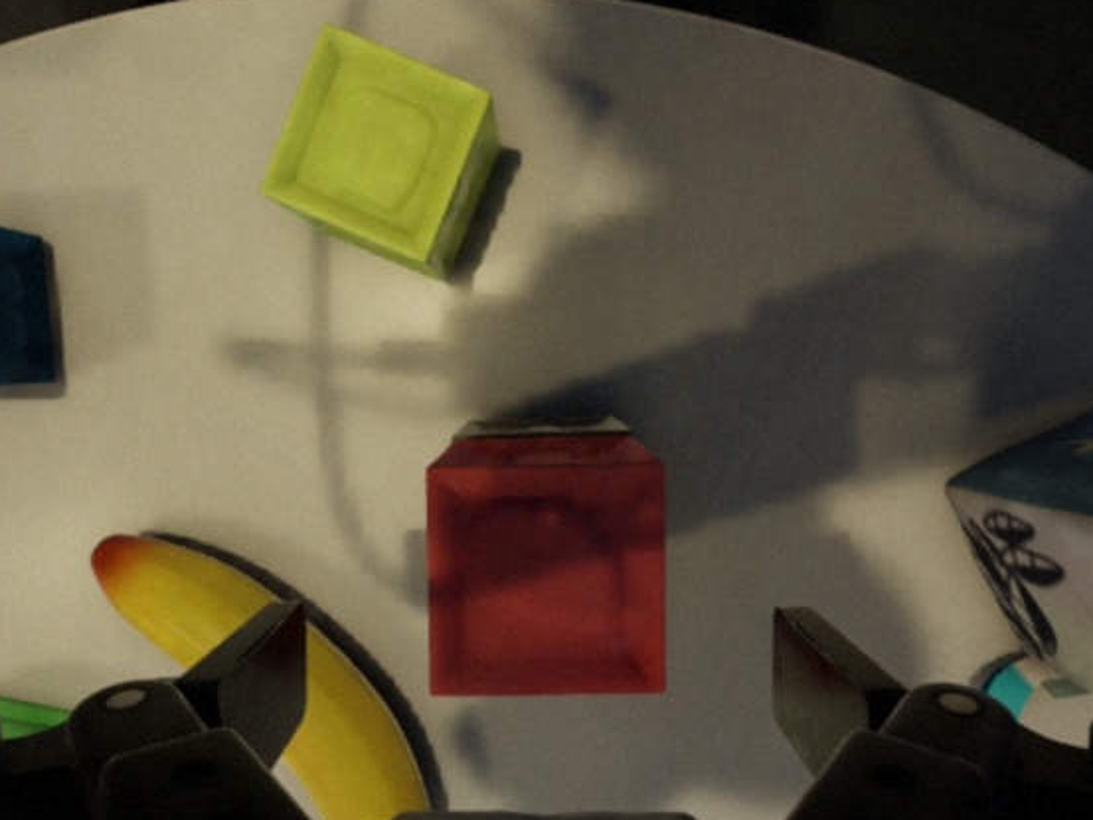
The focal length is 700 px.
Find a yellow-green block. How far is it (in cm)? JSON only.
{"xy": [420, 184], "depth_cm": 21.0}
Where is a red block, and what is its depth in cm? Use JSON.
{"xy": [506, 595], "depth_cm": 15.8}
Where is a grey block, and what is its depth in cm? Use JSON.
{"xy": [504, 425], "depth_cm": 25.8}
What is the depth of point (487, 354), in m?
0.262
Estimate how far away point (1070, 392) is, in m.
0.260
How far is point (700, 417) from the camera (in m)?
0.262
